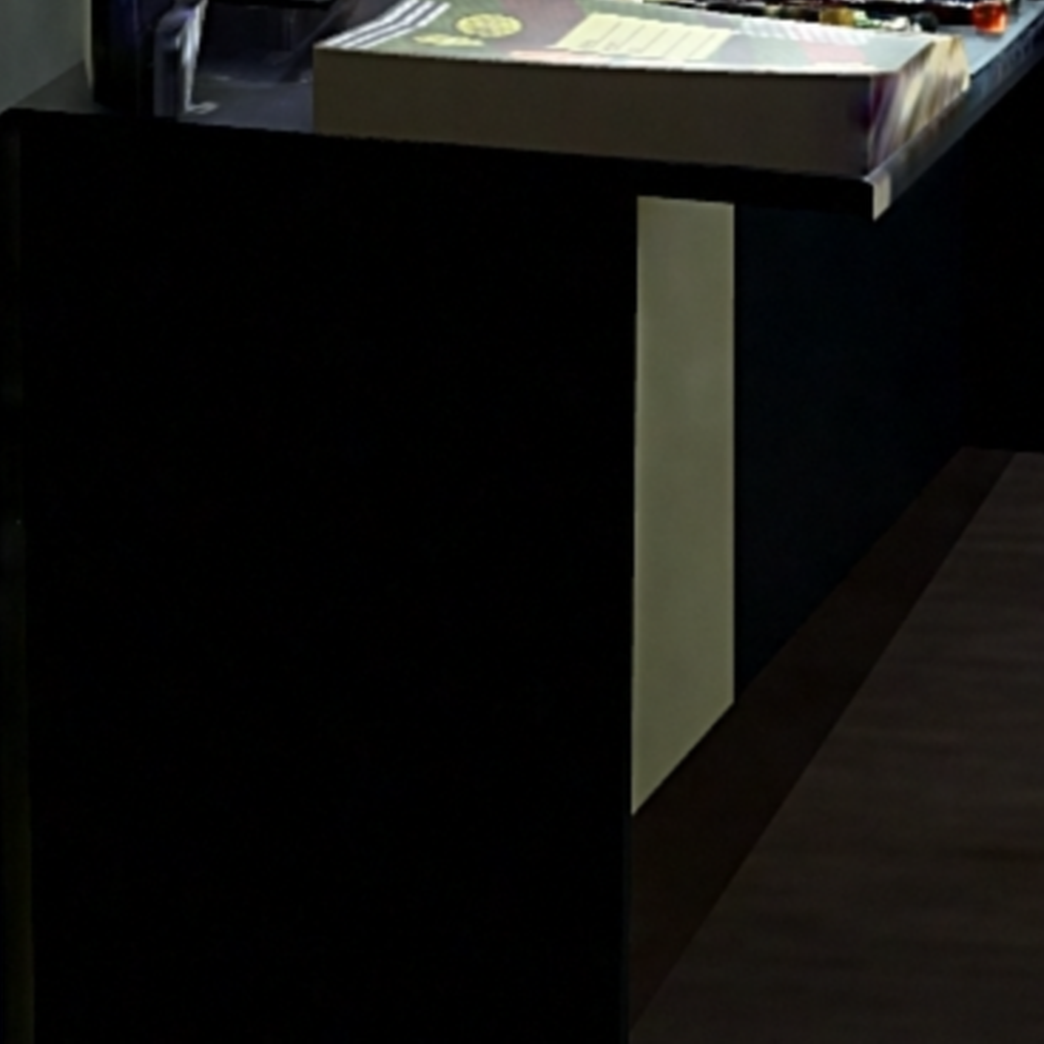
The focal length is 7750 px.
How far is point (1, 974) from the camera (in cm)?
396.0
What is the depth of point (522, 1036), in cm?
393.2
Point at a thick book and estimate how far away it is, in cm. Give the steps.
Location: (741, 106)
Edge pixels: (313, 46), (961, 93)
Size in pixels = √((961 - 313)² + (93 - 46)²) = 650 px
Physical size ≈ 32.9 cm
Distance from the camera = focal length × physical size / size in pixels = 7750 × 32.9 / 650 = 392.3 cm
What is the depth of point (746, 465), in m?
5.30
